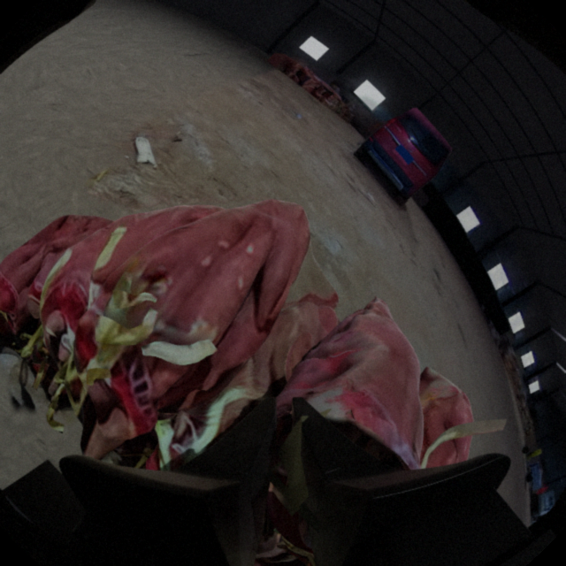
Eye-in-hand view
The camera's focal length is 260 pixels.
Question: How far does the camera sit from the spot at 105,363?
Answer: 0.140 m.

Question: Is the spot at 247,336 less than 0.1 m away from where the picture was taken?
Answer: No.

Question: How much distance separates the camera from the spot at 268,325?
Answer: 0.235 m.

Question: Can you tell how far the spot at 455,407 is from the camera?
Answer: 0.256 m.

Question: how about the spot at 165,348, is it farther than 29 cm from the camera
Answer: No.

